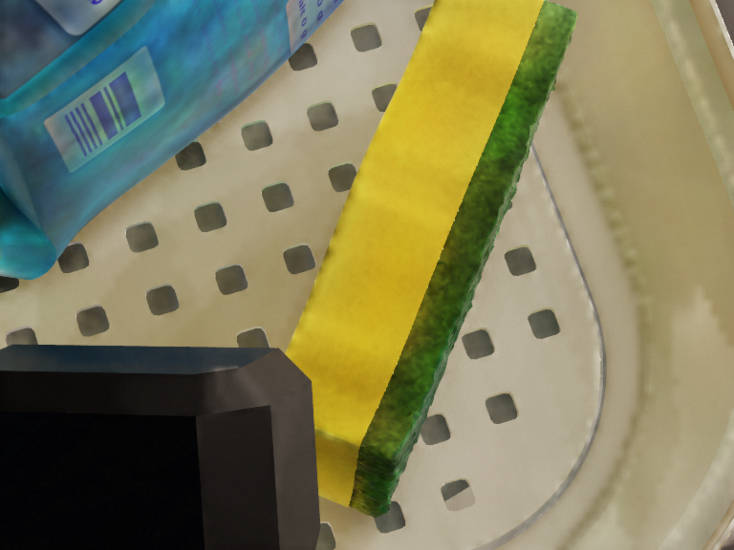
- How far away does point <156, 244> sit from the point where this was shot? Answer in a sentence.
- It's about 524 millimetres away.
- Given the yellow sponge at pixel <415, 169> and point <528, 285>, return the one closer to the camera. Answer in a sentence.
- The nearer one is the yellow sponge at pixel <415, 169>.
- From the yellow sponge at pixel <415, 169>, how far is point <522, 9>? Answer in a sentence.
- My estimate is 44 millimetres.
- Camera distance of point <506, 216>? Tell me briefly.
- About 528 millimetres.
